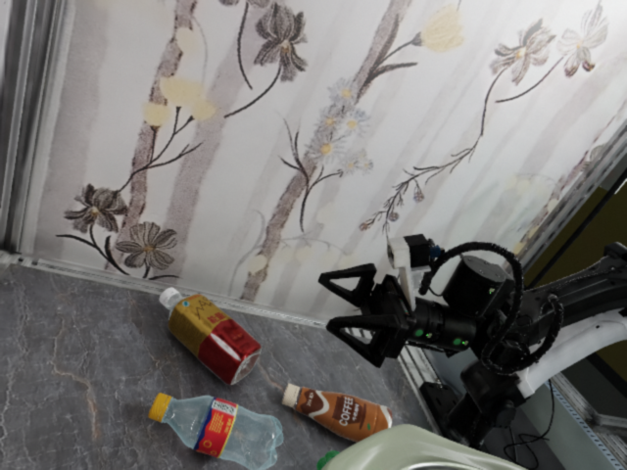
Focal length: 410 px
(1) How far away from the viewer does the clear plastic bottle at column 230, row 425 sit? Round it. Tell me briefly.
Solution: Approximately 48 centimetres.
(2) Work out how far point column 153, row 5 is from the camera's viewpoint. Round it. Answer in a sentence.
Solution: It's about 56 centimetres away.
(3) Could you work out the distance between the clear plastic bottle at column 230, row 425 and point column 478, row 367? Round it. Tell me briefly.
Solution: Somewhere around 41 centimetres.
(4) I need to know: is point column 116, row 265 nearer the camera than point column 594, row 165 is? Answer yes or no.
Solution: yes
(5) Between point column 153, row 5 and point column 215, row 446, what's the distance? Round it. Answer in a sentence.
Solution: It comes to 58 centimetres.
